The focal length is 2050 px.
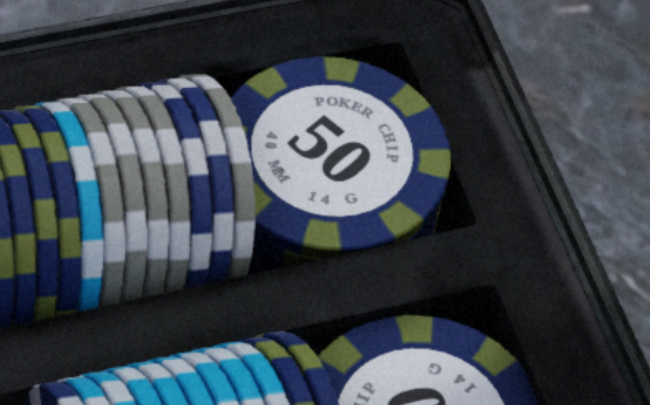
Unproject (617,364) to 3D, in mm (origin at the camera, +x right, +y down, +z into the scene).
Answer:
(46, 25, 320)

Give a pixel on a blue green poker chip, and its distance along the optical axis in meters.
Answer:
(21, 132), 0.317 meters

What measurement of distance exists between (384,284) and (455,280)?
1.2 cm

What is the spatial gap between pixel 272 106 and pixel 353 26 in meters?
0.023

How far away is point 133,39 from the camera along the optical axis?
1.142 feet

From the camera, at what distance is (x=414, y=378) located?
0.318 metres

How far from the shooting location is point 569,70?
42.0cm

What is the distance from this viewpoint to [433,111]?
0.344 metres

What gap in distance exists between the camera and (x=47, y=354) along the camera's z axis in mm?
312

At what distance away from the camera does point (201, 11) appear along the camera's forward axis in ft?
1.153

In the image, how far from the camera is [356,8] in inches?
14.02

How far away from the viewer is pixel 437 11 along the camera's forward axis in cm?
35.7

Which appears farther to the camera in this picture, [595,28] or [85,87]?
[595,28]

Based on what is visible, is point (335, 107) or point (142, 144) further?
point (335, 107)

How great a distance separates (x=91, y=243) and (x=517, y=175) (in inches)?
2.88

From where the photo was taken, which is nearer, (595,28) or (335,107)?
(335,107)

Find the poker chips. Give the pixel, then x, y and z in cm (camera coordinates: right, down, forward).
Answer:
(341, 172), at (0.3, -0.5, 33.5)

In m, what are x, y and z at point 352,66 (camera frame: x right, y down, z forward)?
(0.005, -0.023, 0.348)

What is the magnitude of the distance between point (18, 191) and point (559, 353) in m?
0.087
